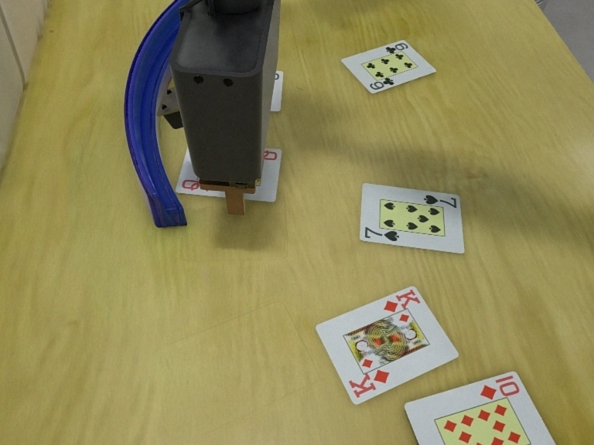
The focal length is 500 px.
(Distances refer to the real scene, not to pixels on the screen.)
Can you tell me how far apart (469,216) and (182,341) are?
0.259 metres

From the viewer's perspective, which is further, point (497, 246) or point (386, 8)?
point (386, 8)

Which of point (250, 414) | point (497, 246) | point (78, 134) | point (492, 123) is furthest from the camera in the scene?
point (492, 123)

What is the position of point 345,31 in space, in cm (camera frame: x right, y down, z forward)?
(5.6, -22.1, 57.6)

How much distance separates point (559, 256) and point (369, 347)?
18.5 cm

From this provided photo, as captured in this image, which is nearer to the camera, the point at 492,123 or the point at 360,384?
the point at 360,384

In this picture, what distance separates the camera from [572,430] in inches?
13.07

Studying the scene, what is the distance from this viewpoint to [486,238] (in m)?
0.419

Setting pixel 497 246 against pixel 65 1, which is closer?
pixel 497 246

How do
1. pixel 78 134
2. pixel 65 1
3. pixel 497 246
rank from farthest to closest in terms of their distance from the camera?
1. pixel 65 1
2. pixel 78 134
3. pixel 497 246

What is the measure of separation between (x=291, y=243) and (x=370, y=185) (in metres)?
0.094

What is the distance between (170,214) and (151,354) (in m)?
0.108

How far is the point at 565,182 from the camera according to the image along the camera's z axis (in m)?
0.460

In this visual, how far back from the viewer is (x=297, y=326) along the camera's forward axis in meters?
0.364

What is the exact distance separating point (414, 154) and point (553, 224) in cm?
13.5

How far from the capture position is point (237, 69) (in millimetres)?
254

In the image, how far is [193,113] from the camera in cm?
27.3

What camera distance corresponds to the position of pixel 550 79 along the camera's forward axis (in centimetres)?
54.6

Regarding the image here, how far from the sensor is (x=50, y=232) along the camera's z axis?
39.8 centimetres

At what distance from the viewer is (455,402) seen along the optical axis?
0.335 metres

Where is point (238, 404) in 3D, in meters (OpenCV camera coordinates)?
(-0.039, 0.120, 0.330)

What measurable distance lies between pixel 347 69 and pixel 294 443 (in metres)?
0.379

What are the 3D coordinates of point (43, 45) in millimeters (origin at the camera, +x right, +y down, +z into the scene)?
(-270, -188, 531)
